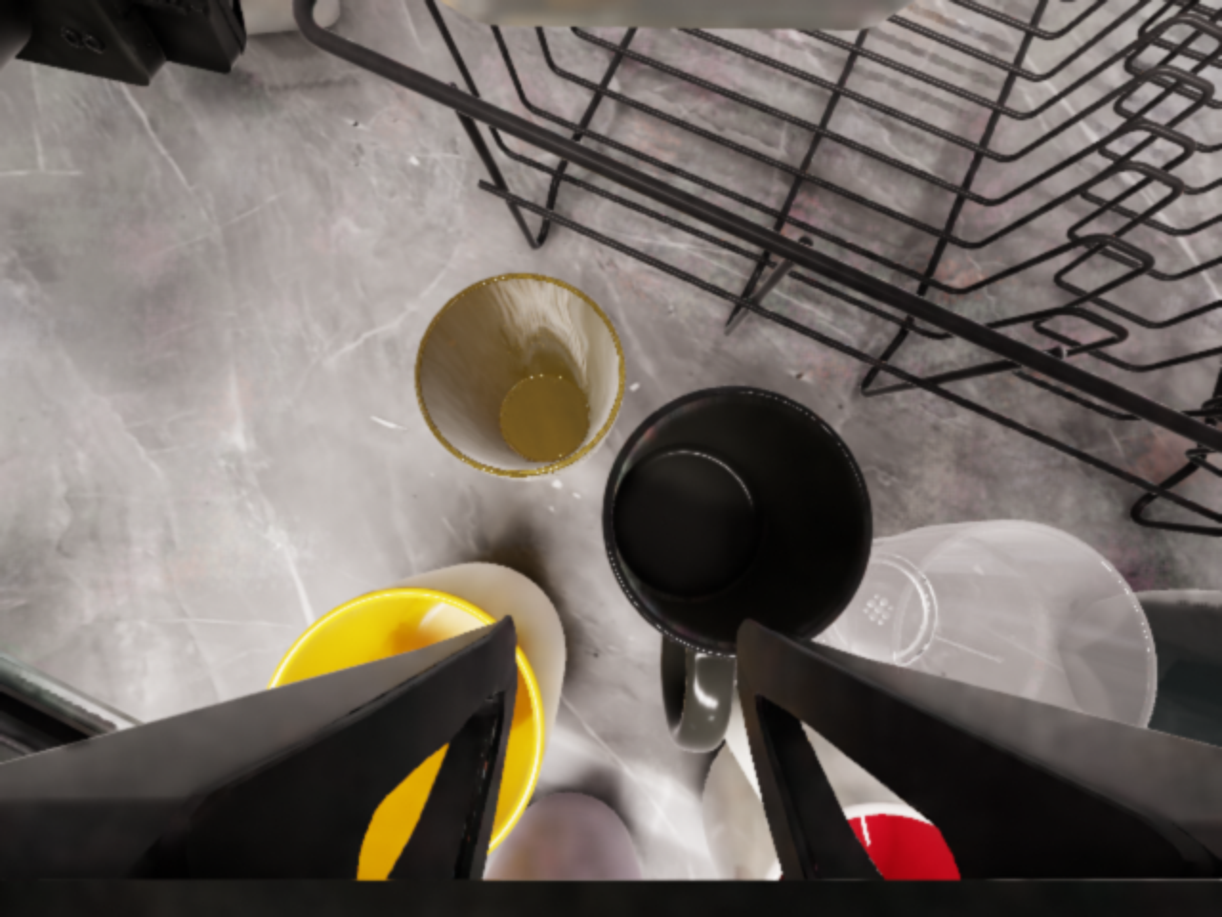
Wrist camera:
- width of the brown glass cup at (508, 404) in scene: 73 mm
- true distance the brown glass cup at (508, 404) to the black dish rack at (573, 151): 130 mm
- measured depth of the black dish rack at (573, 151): 139 mm
